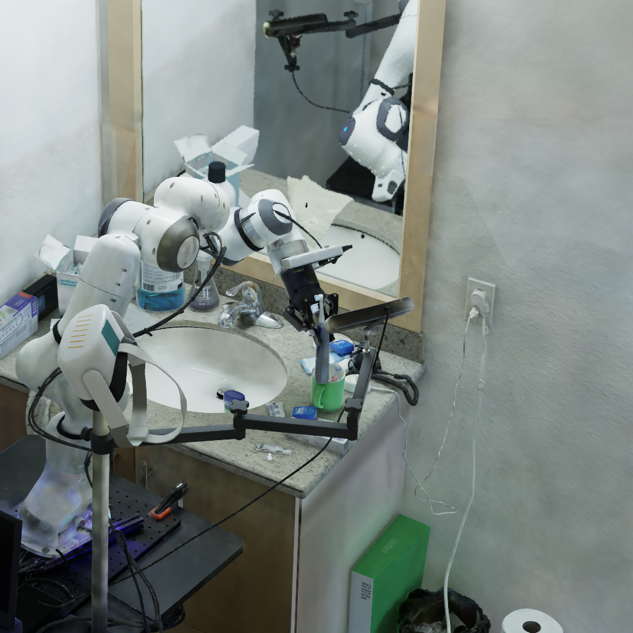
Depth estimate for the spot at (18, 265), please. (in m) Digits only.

4.70

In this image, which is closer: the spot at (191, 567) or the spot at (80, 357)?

spot at (80, 357)

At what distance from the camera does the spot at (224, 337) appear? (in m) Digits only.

4.81

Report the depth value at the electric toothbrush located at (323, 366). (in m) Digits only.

4.40

